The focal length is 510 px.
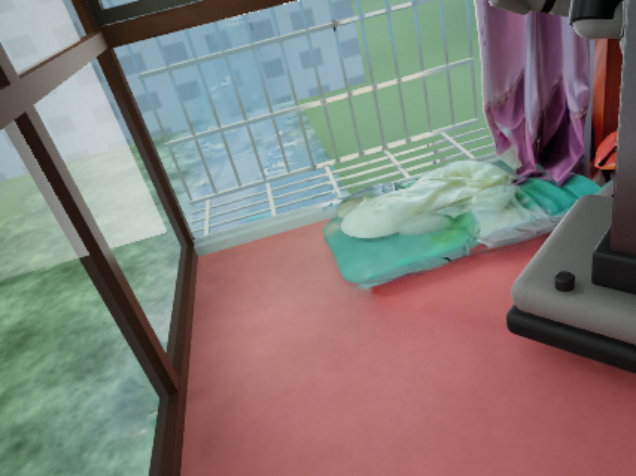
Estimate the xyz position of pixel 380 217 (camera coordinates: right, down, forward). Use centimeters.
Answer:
(21.2, -6.8, 170.4)

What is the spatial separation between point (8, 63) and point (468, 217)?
4.169 ft

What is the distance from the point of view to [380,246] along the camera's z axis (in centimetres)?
168.0

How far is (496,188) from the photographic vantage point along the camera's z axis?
5.598 ft

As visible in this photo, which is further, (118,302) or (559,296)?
(118,302)

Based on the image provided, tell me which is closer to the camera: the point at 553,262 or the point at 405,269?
the point at 553,262

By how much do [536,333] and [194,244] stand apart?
1326mm

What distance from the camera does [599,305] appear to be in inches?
39.58

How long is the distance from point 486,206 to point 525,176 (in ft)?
0.853

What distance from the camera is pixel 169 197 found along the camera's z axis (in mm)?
1899

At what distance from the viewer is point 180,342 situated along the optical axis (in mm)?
1487

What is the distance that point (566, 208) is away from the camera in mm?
1566

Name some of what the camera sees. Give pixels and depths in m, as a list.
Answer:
- pale yellow green cloth (444, 189): 1.749 m
- pale crumpled cloth (502, 206): 1.631 m
- green mat (356, 262): 1.652 m

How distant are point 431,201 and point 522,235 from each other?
325 mm

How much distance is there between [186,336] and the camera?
1.530 meters

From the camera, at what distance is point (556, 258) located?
3.782 feet

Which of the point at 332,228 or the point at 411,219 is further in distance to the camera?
the point at 332,228

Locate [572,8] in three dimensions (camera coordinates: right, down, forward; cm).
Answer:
(49.1, -44.3, 95.8)
